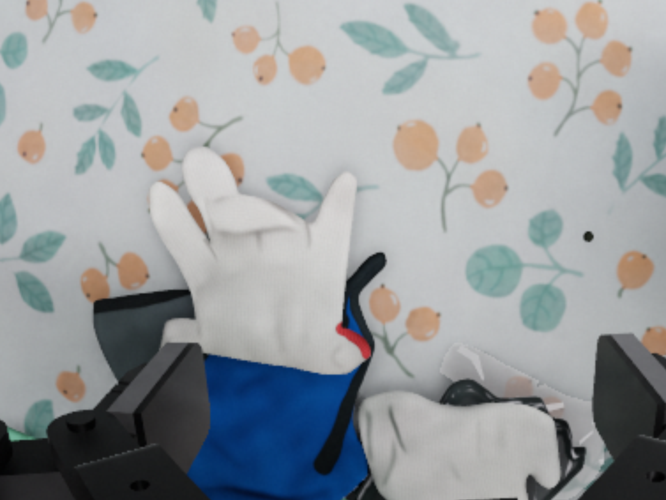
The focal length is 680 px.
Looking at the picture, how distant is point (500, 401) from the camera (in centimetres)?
40.4

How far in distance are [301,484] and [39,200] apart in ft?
0.810

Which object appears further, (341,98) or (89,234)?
(89,234)

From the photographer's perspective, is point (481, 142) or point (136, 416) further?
point (481, 142)

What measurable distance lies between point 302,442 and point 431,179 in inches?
7.25

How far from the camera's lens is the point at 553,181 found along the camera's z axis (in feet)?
1.249

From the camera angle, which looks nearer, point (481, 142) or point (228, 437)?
point (481, 142)

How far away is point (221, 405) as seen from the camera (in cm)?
41.9

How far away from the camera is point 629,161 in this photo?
374mm

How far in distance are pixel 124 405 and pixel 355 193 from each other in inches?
11.41

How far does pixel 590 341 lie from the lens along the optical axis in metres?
0.401

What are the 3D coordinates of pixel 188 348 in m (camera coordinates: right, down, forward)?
(-0.030, 0.021, 0.139)

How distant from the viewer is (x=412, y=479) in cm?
40.7

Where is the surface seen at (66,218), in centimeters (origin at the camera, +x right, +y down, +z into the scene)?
(-17.0, -1.8, 41.1)

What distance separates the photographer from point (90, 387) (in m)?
0.437

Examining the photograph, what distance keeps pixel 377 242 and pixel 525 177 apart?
95 mm

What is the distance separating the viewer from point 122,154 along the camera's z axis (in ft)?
1.308
